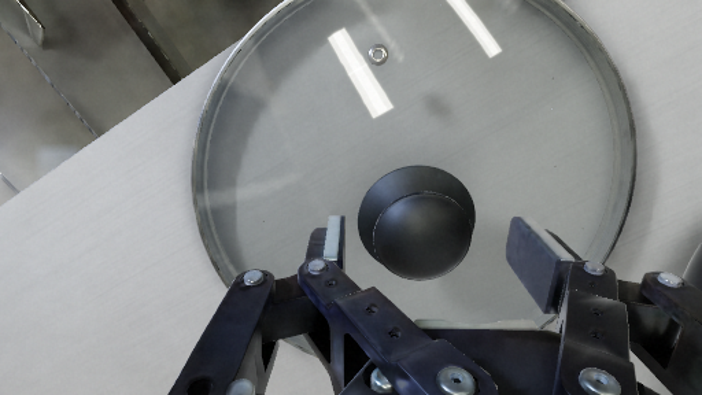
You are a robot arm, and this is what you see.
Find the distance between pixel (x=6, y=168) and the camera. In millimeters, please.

Measured from the camera, pixel (x=6, y=168) is 483 mm away.

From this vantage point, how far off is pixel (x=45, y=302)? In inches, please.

The distance between the lens and pixel (x=45, y=302) is 10.1 in.

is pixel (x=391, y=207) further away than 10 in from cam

no

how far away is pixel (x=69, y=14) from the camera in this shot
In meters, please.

Pixel (x=69, y=14) has a depth from the camera of 0.754 m.

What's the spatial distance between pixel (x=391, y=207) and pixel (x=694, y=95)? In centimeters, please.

Pixel (x=391, y=207) and pixel (x=694, y=95) are 17.9 cm apart.

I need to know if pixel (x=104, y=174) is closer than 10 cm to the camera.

no

